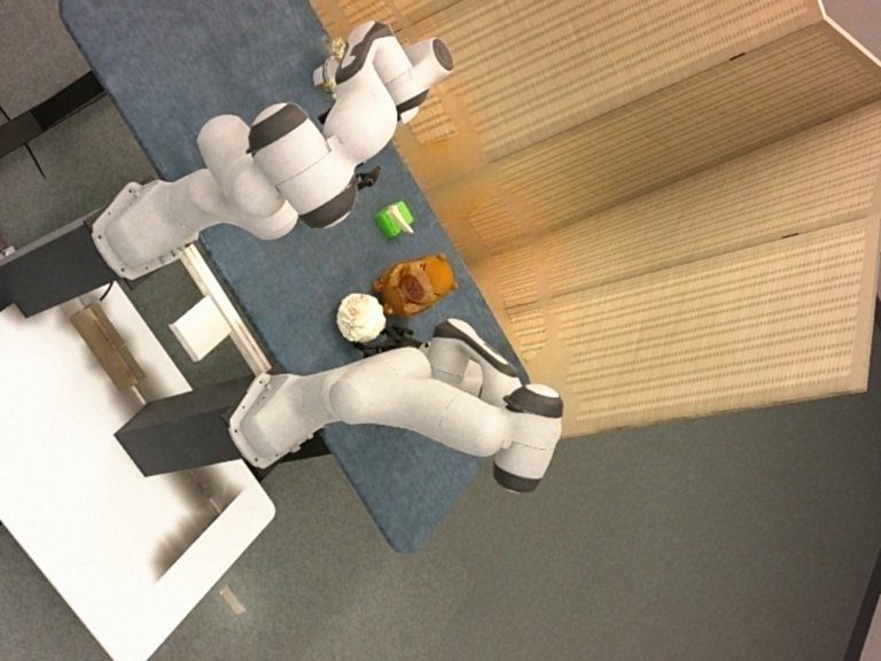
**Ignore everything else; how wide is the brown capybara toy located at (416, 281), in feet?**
0.4

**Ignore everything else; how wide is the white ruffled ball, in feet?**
0.4

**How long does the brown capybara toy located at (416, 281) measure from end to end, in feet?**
0.6

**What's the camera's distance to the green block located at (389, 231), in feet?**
9.5

